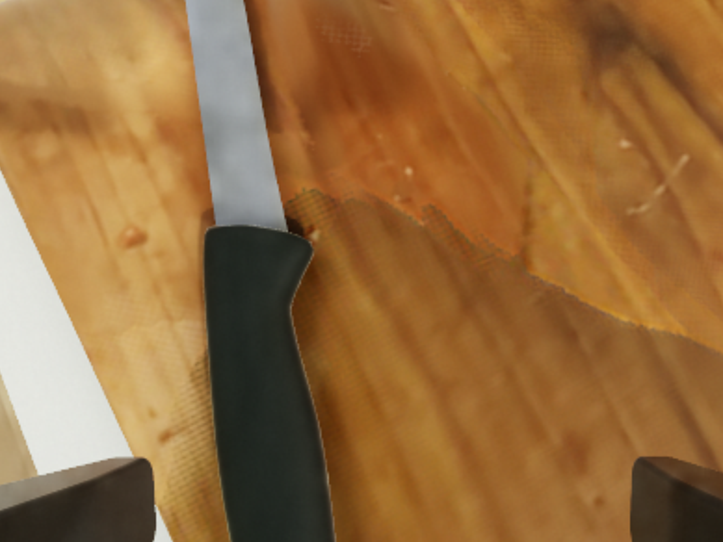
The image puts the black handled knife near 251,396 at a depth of 0.188 m.
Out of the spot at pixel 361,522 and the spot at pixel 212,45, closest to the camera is the spot at pixel 361,522.
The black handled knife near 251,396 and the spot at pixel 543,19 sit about 0.156 m from each other.
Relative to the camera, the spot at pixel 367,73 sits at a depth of 0.230 m.
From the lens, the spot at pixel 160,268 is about 0.220 m away.
